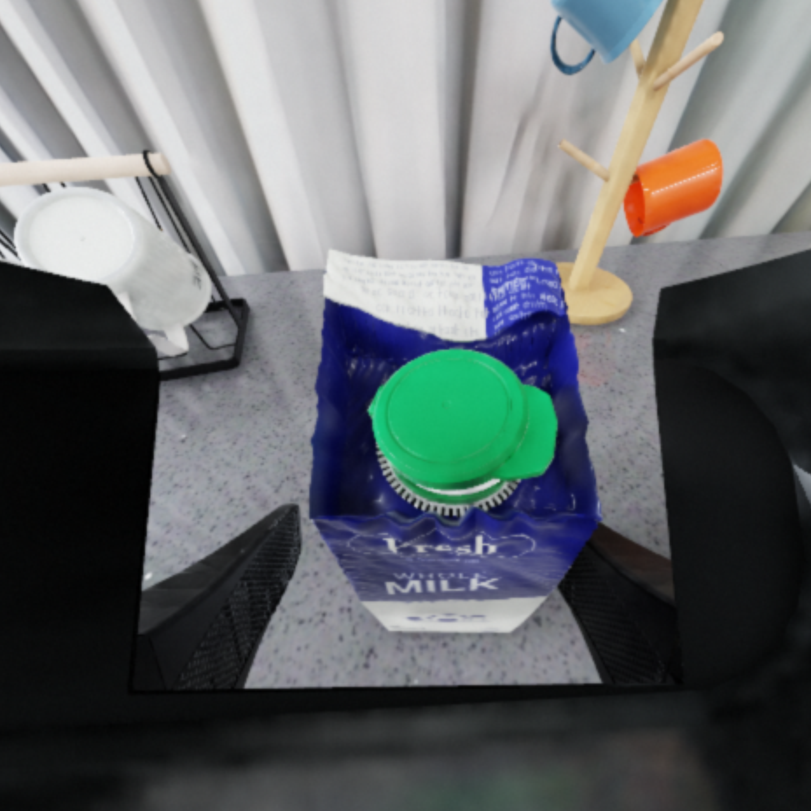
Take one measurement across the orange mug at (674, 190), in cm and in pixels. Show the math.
True size ~ 6.8 cm
Opposite edges: (660, 155), (686, 218)
Size in the image = sqrt((686 - 660)**2 + (218 - 155)**2) = 68 px
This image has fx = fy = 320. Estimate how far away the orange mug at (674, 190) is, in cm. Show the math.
Depth = focal length * true size / size in the image = 320 * 6.8 / 68 = 32.0 cm
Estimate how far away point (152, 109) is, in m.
0.35
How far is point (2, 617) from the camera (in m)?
0.02
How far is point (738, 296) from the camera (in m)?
0.01
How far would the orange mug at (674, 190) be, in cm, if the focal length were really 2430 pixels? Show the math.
Depth = focal length * true size / size in the image = 2430 * 6.8 / 68 = 243.0 cm
